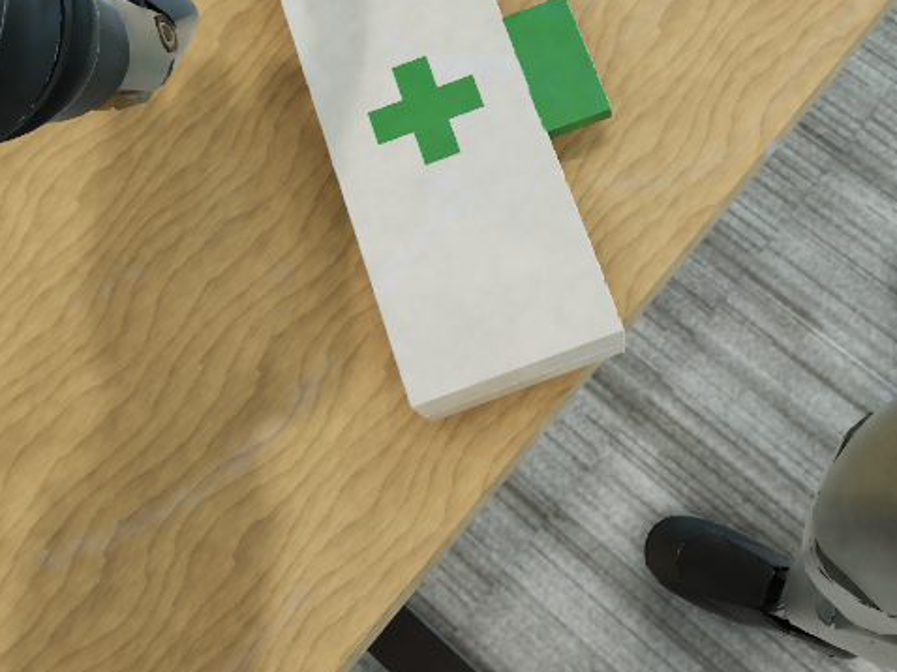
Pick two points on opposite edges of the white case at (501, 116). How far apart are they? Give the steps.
True span ~ 7.4 cm
Edge pixels: (334, 169), (602, 84)
Span in the image = sqrt((602 - 334)**2 + (169 - 84)**2) = 281 px
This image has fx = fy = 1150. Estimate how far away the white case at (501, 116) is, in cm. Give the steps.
Depth = focal length * true span / span in the image = 1150 * 7.4 / 281 = 30.3 cm
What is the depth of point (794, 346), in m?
1.07
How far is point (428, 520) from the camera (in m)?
0.30
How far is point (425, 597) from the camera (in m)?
1.04
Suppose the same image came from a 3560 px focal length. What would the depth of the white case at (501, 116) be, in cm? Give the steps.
Depth = focal length * true span / span in the image = 3560 * 7.4 / 281 = 93.8 cm
